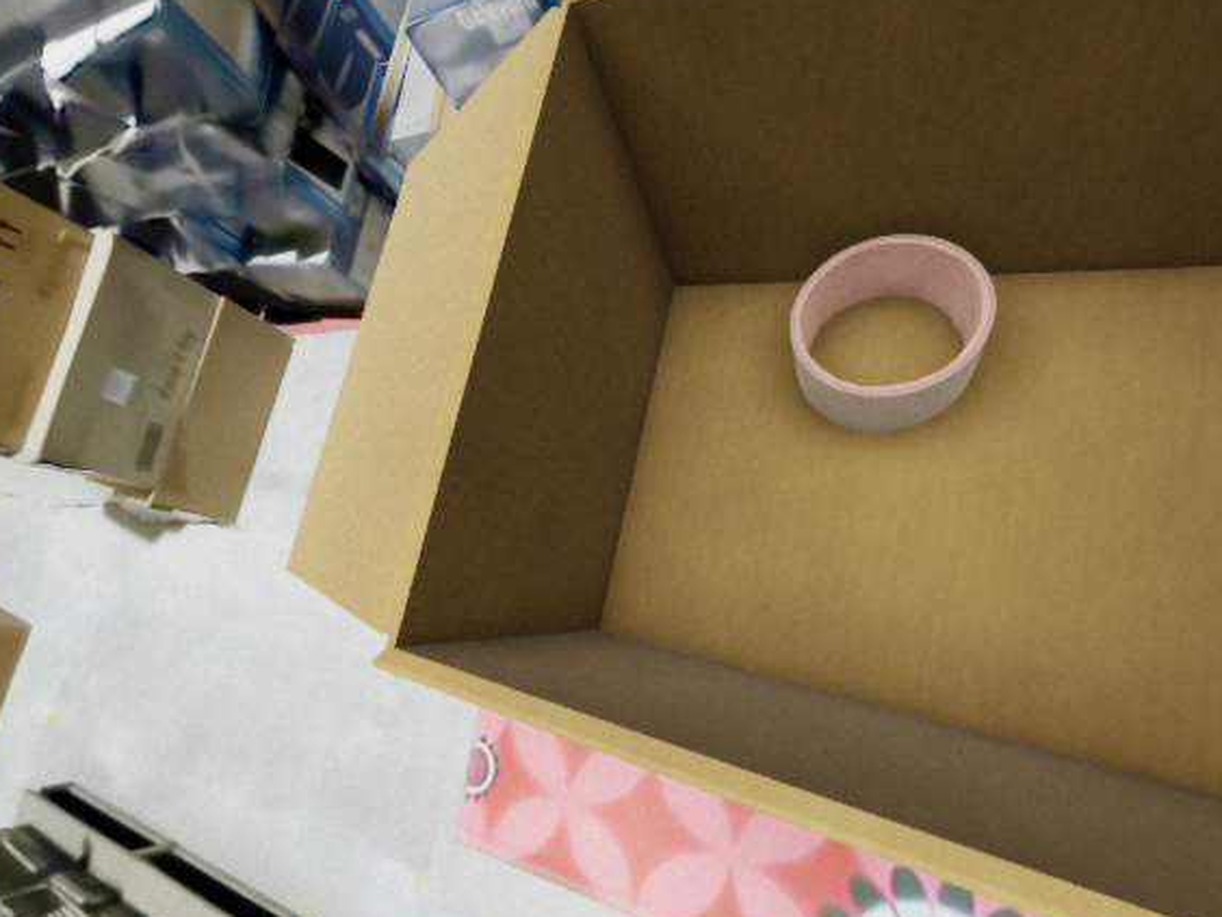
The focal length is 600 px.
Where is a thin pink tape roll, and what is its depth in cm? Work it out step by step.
Location: (954, 269)
Endpoints: (893, 234), (893, 428)
Apparent size = 428 − 234 = 194 px
Actual size ≈ 9.5 cm
Distance from the camera = focal length × actual size ÷ apparent size = 600 × 9.5 ÷ 194 = 29.4 cm
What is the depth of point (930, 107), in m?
0.242
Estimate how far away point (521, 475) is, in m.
0.260
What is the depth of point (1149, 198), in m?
0.253
